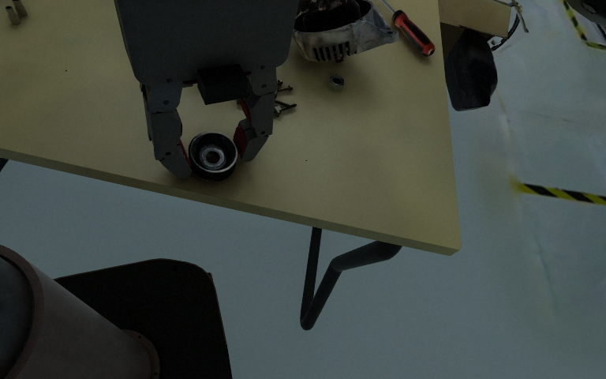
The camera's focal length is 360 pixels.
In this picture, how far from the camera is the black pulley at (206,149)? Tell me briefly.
From the lens, the black pulley at (206,149) is about 0.477 meters away.
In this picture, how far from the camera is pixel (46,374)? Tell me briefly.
From the lens, pixel (46,374) is about 0.325 meters away.
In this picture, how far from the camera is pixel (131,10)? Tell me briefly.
From the lens, pixel (131,10) is about 0.260 meters away.
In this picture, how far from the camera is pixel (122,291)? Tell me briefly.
From the lens, pixel (122,291) is about 0.874 meters away.
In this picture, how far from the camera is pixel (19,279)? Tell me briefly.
From the lens, pixel (19,279) is about 0.304 meters away.
